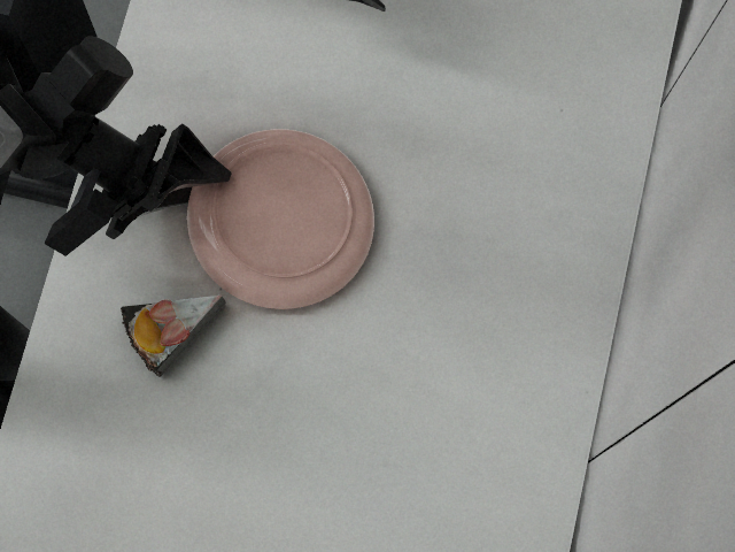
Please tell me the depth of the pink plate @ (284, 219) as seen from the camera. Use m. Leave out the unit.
1.52
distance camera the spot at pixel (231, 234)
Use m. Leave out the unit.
1.51
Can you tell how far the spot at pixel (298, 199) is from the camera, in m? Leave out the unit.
1.52
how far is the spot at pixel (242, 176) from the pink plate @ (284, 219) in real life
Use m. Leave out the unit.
0.06
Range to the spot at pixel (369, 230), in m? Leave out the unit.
1.53
